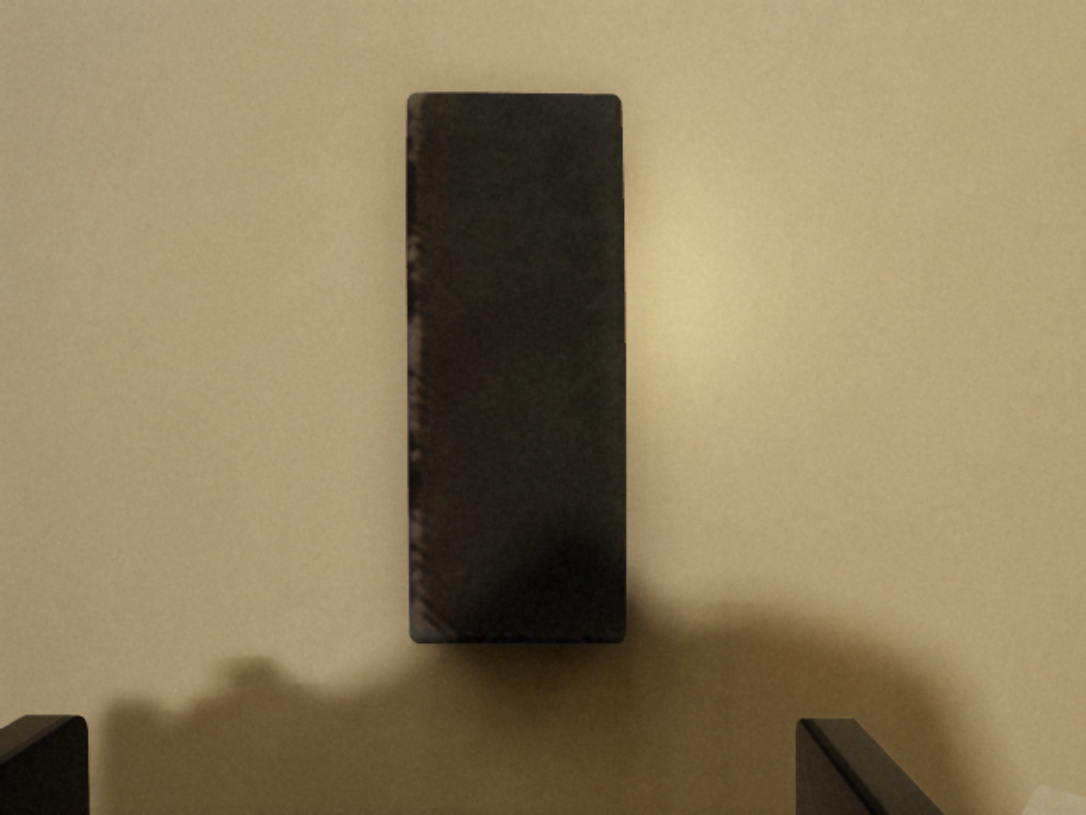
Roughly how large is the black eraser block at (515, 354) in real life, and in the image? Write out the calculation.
Physical span: about 12.3 cm
Edges: (515, 93), (515, 643)
Span in the image = 643 - 93 = 550 px
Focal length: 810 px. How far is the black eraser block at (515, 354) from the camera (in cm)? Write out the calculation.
Depth = focal length * physical span / span in the image = 810 * 12.3 / 550 = 18.1 cm
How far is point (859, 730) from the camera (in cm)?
9.1
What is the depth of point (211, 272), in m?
0.21
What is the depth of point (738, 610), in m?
0.21
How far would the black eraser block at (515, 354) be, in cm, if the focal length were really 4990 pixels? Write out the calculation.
Depth = focal length * physical span / span in the image = 4990 * 12.3 / 550 = 111.6 cm
